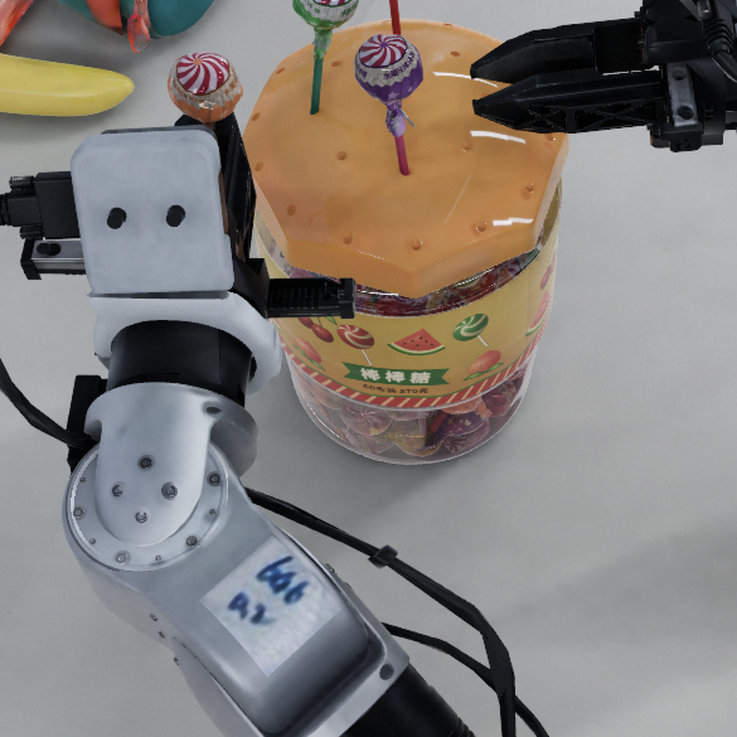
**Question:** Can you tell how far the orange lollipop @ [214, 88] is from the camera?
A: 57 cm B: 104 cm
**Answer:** A

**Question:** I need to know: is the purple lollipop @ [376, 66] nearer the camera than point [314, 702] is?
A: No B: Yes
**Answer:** A

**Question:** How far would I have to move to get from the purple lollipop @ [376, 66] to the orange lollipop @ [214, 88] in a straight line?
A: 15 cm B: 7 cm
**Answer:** B

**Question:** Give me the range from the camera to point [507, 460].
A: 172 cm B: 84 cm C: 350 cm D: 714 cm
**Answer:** B

